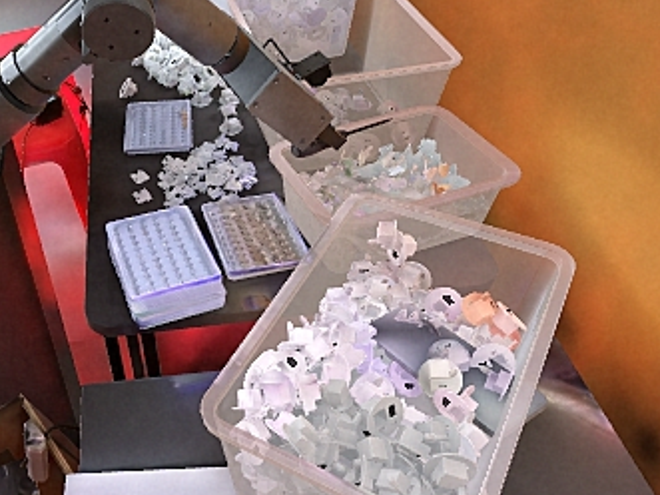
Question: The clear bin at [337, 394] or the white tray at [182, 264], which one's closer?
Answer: the clear bin

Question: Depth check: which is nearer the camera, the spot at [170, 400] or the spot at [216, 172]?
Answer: The spot at [170, 400] is in front.

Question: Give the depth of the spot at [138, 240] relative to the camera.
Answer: It's roughly 738 mm from the lens.

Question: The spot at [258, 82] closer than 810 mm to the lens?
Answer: yes

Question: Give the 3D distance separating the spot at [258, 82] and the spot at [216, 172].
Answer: roughly 314 mm

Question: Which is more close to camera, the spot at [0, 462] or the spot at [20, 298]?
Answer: The spot at [0, 462] is closer to the camera.

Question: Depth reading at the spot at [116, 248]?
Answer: Close to 720 mm.

